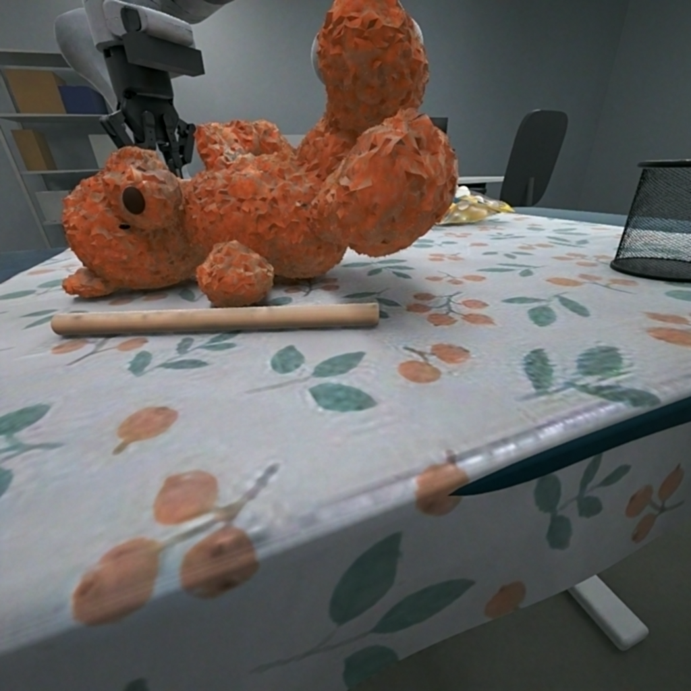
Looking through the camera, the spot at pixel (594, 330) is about 22 centimeters away.
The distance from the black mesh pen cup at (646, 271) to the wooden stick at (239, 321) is 38 centimeters.
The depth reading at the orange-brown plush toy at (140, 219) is 28 centimeters.
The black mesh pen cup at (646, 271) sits 32 centimeters from the camera.
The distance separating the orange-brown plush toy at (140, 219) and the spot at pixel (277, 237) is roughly 11 centimeters.
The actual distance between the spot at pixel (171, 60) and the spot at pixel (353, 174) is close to 41 centimeters.
